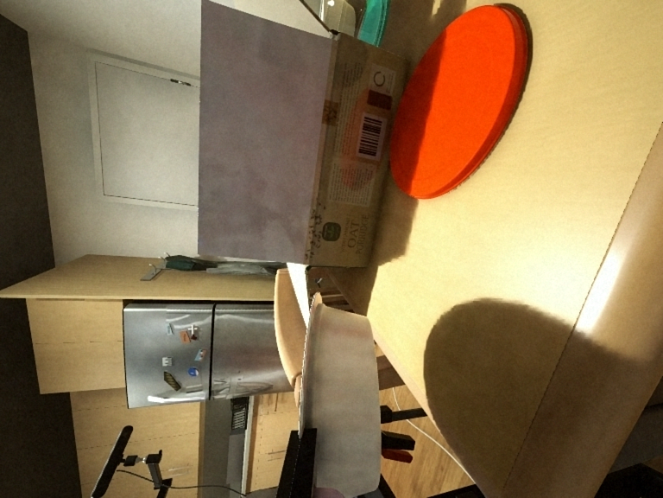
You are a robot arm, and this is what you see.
What distance separates the cardboard box at pixel (282, 115) from the camera (millimetres)? Digits only.
275
Do you think the surface at (548, 57) or the orange round disc at pixel (444, 128) is closer to the camera?
surface at (548, 57)
Relative to the camera, is the surface at (647, 10) nearer than the surface at (291, 40)? Write 1 for yes and 0 for no.
1
